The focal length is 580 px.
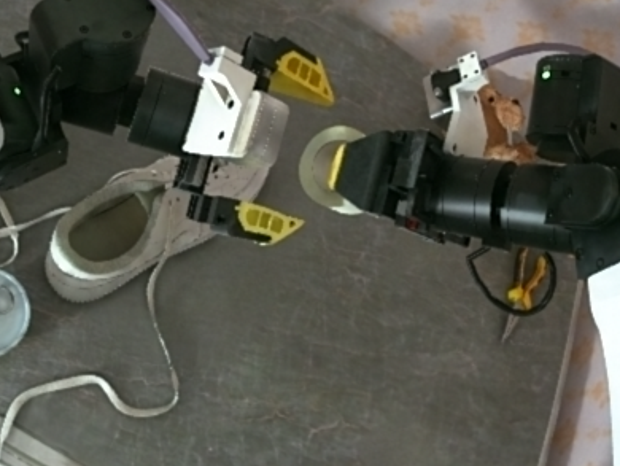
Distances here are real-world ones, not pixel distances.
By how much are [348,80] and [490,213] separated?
0.461m

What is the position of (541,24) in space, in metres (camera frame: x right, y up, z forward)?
(0.320, 0.286, 0.718)

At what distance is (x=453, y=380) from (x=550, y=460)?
257mm

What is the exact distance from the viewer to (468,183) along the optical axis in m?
0.370

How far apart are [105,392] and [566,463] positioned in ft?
2.098

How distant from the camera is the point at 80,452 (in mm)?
503

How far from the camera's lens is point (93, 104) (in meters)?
0.357

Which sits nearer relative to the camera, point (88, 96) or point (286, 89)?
point (88, 96)

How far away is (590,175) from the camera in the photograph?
0.890 feet

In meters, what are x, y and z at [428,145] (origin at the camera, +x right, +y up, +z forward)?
(0.079, 0.058, 0.378)

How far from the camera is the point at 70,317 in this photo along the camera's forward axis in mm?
539

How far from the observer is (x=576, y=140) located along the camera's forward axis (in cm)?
30.3

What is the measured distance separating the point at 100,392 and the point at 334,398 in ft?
0.829

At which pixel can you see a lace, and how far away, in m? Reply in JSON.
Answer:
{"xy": [10, 228], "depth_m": 0.532}

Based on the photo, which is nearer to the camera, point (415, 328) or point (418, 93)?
point (415, 328)

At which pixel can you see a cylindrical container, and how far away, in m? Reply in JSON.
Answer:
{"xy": [2, 304], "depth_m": 0.444}

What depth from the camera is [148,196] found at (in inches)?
19.64

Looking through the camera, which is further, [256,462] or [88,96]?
[256,462]

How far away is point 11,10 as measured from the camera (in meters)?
0.598
